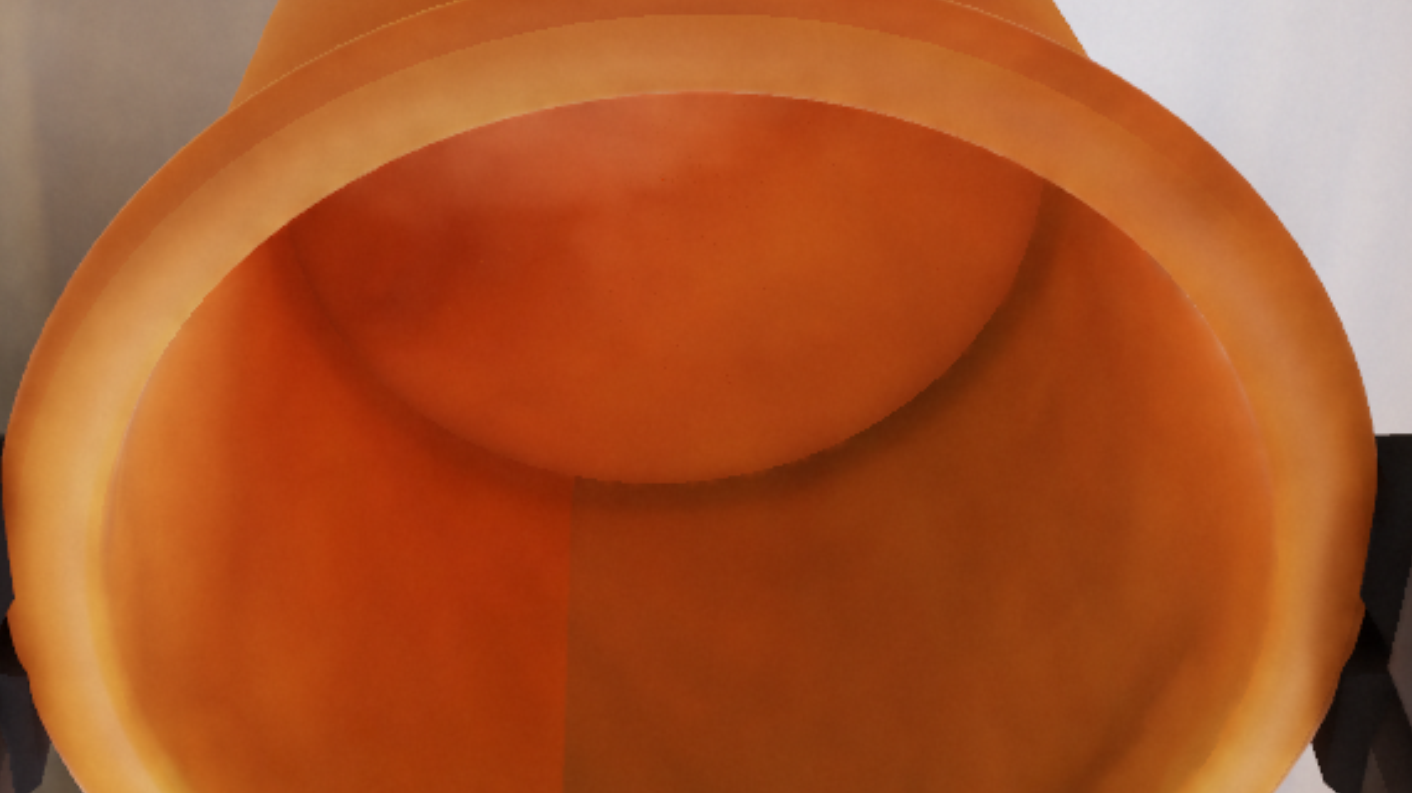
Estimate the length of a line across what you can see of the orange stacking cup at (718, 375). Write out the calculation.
Actual span: about 5.5 cm
Endpoints: (22, 375), (1362, 375)
Apparent span = 1362 - 22 = 1340 px
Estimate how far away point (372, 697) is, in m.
0.138
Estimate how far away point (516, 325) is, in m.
0.151
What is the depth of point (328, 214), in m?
0.147
